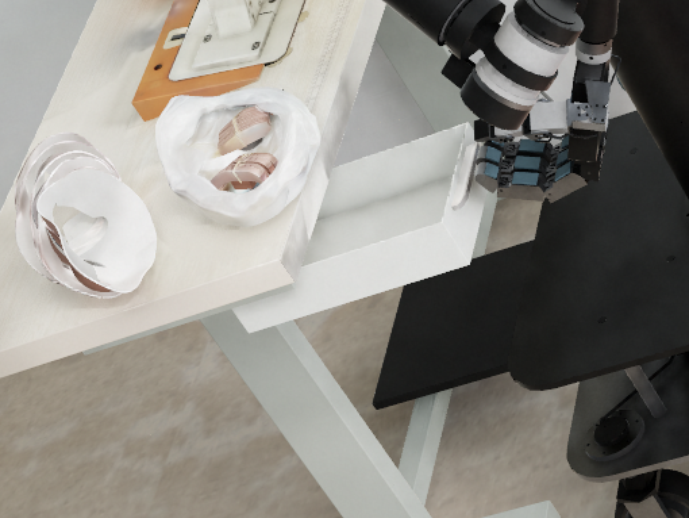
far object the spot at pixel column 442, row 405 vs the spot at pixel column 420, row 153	spot at pixel column 442, row 405
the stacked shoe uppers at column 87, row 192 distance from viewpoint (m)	3.50
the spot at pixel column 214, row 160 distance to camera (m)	3.44
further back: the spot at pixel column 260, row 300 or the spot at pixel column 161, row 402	spot at pixel column 161, row 402
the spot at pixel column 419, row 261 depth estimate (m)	3.24
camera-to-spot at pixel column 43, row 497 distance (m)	4.68
